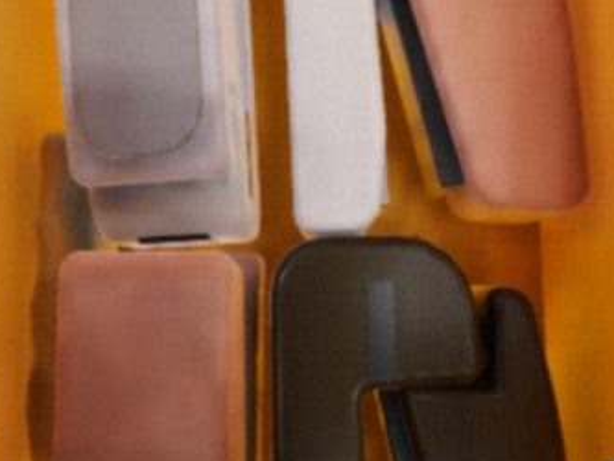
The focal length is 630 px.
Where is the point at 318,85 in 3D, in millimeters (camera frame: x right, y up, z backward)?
(1, 23, -102)

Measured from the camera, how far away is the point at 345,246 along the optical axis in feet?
0.33

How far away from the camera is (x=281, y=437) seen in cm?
9.8

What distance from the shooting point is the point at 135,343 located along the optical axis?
0.265 feet

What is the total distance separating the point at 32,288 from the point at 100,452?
0.04 meters

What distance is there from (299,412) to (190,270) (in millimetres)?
31

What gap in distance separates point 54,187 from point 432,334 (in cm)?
6.7

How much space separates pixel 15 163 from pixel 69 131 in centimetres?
2.5

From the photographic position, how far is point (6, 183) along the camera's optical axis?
102mm

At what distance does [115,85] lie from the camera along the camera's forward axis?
85 mm

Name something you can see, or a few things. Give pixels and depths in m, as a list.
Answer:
- white pink stapler (509, 32): 0.102 m
- white grey stapler (185, 94): 0.084 m

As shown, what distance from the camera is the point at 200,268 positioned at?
8.2 centimetres

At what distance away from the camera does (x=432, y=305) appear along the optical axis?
99 mm

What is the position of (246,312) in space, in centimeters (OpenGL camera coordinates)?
(-1.1, -1.4, -11.0)

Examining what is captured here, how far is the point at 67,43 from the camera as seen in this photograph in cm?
8.6
